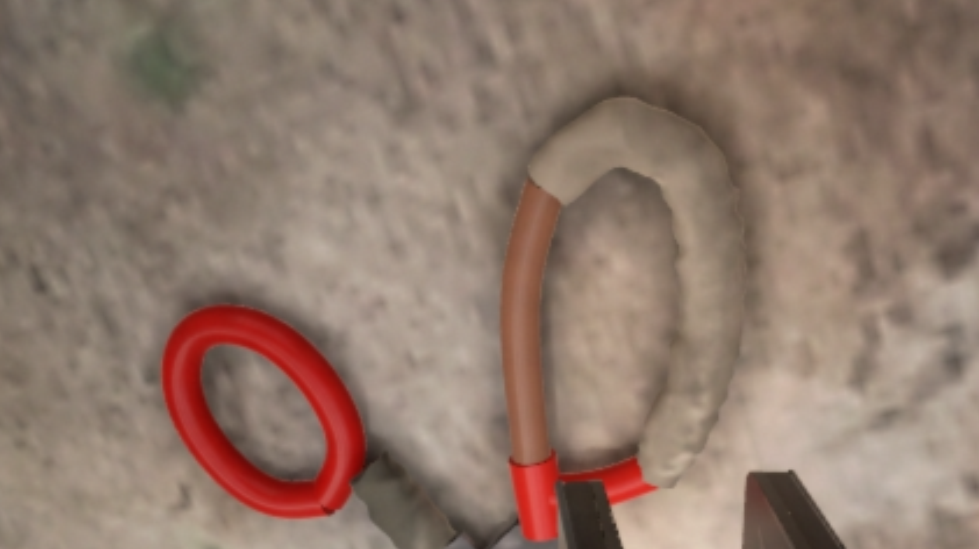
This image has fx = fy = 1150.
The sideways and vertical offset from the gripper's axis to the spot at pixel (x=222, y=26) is 8 cm left and 7 cm up.
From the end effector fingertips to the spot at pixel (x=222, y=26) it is 15 cm.
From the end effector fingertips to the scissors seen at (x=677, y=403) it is 7 cm.
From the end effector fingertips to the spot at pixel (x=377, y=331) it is 11 cm.
